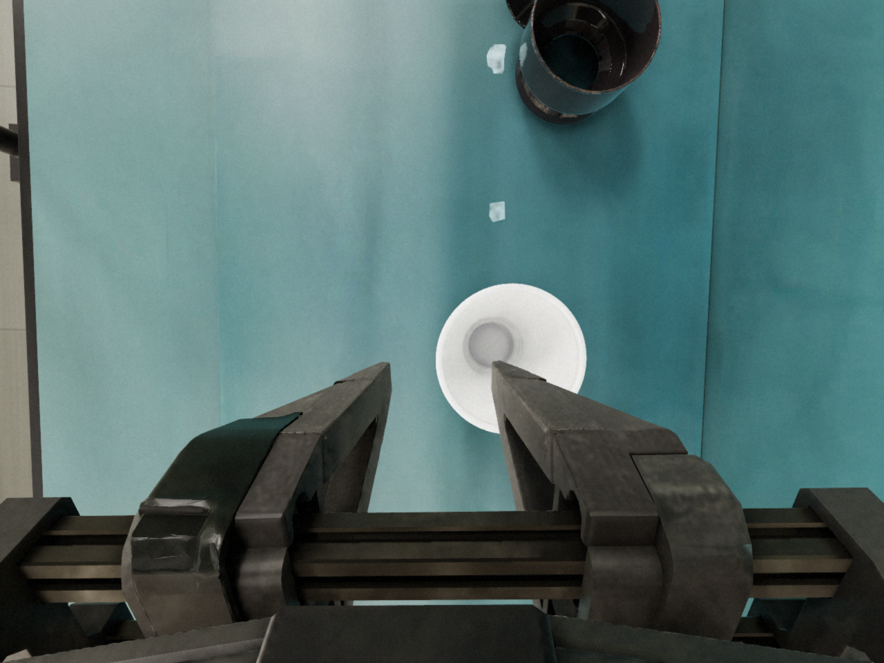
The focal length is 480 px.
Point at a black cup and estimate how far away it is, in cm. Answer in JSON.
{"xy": [627, 52], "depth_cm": 30.0}
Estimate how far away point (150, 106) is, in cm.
31.5
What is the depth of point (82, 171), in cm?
31.7
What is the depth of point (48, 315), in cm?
32.3
